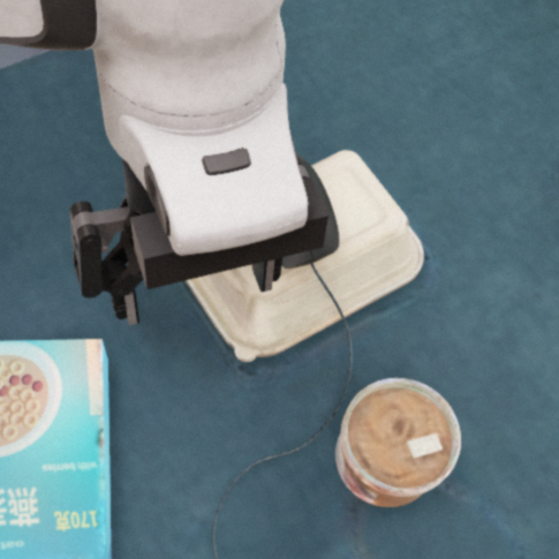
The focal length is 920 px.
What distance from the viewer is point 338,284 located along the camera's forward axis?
0.716m

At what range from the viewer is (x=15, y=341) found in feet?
2.196

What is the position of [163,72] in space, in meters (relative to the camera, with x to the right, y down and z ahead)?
(-0.049, -0.087, 0.390)

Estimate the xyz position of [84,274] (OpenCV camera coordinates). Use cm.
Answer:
(-11.1, -0.3, 52.2)

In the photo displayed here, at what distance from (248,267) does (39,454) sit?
7.97 inches

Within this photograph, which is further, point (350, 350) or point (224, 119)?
point (350, 350)

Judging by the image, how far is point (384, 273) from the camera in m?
0.744

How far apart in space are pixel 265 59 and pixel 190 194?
2.66 inches

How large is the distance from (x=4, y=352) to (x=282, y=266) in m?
0.213

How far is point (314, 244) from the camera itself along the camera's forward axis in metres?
0.454

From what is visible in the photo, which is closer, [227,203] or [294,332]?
[227,203]

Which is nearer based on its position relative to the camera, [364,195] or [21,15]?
[21,15]

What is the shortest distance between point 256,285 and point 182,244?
0.281 metres

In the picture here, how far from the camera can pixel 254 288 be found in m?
0.682

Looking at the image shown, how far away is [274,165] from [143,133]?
0.198 ft

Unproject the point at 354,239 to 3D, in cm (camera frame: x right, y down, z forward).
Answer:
(5.8, -3.1, 70.9)

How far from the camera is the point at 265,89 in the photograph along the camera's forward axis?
16.34 inches

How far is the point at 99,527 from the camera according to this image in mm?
615

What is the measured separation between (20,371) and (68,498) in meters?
0.101

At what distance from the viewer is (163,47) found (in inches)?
14.83

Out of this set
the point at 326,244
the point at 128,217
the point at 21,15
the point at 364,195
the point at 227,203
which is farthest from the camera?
the point at 364,195

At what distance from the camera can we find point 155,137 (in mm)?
411

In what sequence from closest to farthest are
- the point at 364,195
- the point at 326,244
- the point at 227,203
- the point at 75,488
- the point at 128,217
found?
the point at 227,203, the point at 128,217, the point at 75,488, the point at 326,244, the point at 364,195
